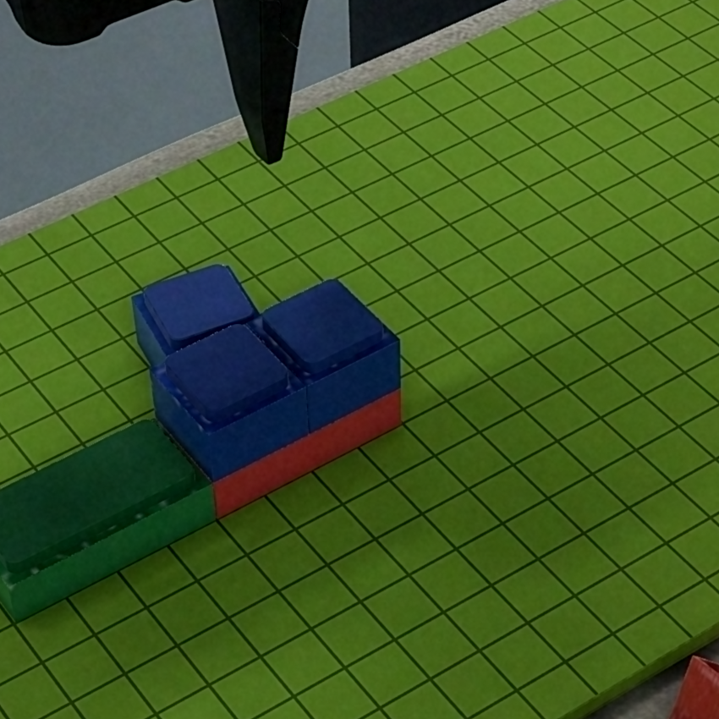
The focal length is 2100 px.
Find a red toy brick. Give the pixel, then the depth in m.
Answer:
(227, 488), 0.583 m

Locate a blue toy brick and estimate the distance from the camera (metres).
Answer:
(238, 380), 0.574 metres

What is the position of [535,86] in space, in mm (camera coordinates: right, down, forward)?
(61, -95, 731)

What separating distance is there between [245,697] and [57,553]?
2.56 inches

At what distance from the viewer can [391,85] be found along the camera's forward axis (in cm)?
73.3

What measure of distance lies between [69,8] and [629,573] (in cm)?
23.1

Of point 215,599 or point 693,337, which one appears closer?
point 215,599

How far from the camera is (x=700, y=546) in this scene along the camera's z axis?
578 millimetres

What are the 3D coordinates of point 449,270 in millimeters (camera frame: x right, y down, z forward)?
(28, -28, 663)

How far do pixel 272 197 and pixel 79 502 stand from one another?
0.160m

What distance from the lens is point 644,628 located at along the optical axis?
55.8 cm

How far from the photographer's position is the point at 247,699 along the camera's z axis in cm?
54.4

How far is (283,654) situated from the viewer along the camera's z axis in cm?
55.4

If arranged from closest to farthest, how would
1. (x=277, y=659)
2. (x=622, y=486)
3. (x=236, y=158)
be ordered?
(x=277, y=659)
(x=622, y=486)
(x=236, y=158)

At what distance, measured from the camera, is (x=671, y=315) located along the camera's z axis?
0.645 meters

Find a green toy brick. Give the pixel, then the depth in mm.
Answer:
(65, 524), 563 mm

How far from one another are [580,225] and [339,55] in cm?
146.5

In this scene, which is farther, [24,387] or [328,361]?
[24,387]

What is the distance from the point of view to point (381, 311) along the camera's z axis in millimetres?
649

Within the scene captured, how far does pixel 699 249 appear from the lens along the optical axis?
2.189 feet
